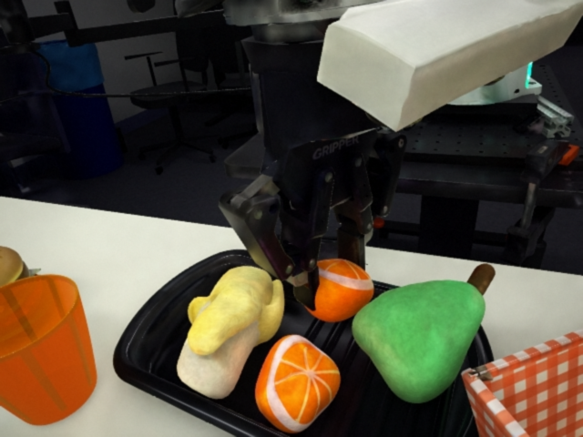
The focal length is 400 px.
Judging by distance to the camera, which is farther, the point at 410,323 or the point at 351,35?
the point at 410,323

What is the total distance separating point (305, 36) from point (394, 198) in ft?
6.495

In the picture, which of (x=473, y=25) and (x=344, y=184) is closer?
(x=473, y=25)

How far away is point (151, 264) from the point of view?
1.397ft

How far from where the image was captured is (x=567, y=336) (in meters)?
0.174

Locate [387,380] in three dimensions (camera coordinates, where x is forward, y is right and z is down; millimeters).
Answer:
(235, 56, 95)

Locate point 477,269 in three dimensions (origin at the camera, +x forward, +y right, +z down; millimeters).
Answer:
(240, 112, 31)

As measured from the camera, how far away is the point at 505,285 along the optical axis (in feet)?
1.134

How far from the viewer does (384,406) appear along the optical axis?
0.843 ft

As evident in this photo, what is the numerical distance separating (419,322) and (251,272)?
0.134 meters

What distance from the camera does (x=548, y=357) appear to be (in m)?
0.170

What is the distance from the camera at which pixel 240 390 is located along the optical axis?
0.916 feet

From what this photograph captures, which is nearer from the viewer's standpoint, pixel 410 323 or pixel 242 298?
pixel 410 323

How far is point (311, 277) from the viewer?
0.259 metres

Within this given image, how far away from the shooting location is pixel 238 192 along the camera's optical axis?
0.217 metres

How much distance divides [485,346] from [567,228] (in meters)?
1.798

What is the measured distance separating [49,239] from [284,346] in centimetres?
38.6
